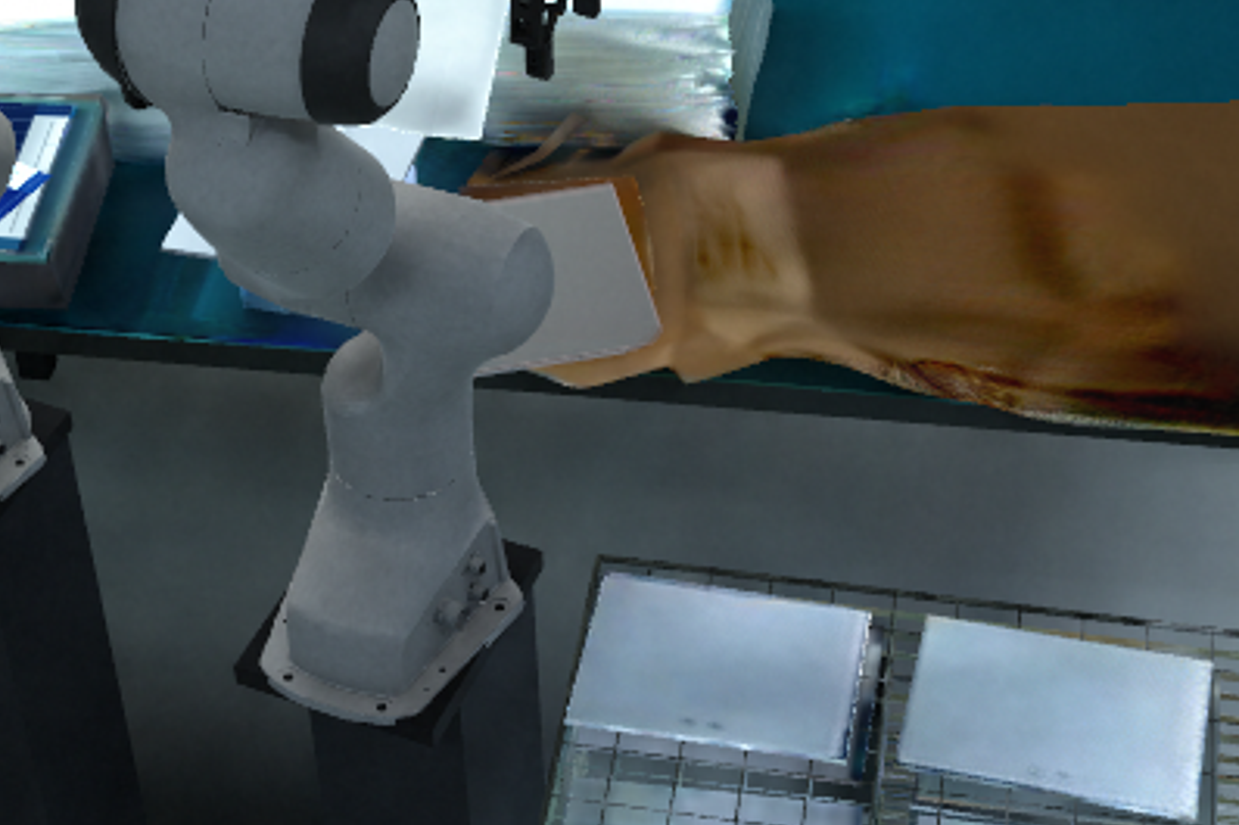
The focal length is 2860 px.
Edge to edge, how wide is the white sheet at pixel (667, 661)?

Approx. 23 cm

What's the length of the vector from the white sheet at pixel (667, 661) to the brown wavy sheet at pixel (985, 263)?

Approx. 46 cm

